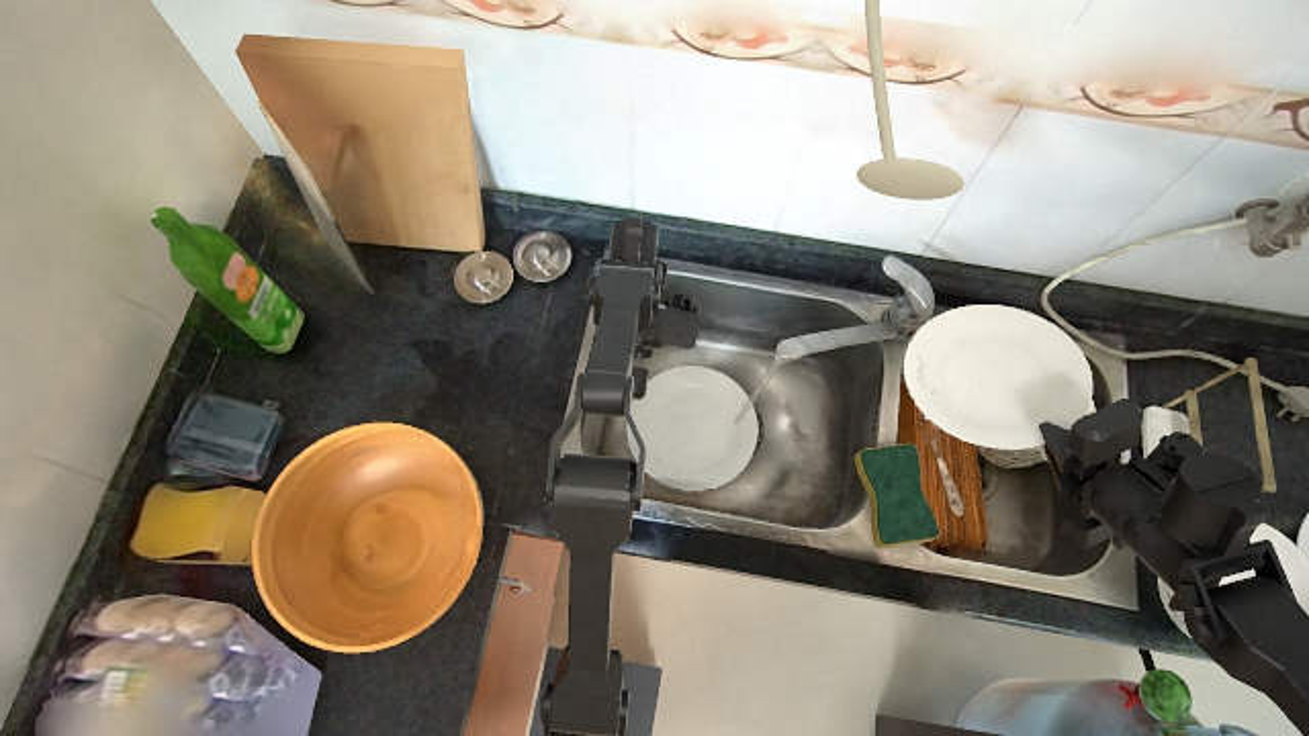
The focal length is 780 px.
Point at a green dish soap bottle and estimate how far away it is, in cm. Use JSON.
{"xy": [260, 313], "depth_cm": 98.3}
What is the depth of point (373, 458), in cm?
95.9
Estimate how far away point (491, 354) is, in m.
1.07
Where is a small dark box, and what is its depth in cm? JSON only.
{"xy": [203, 436], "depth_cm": 100.0}
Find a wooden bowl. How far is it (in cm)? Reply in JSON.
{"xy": [358, 501], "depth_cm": 97.1}
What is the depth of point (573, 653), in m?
0.75
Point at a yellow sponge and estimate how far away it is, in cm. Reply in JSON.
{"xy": [160, 536], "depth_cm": 94.1}
